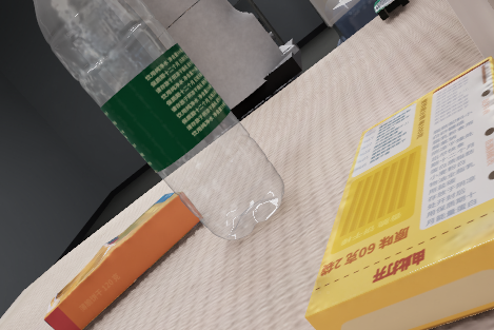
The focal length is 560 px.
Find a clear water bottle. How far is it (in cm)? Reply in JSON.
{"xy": [170, 101], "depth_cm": 32.8}
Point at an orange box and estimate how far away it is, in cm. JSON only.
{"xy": [93, 286], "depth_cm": 44.6}
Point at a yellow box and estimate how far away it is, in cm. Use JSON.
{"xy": [467, 206], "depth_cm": 17.1}
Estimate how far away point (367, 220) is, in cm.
21.0
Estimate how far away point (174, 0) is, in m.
0.76
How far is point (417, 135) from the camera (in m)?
0.24
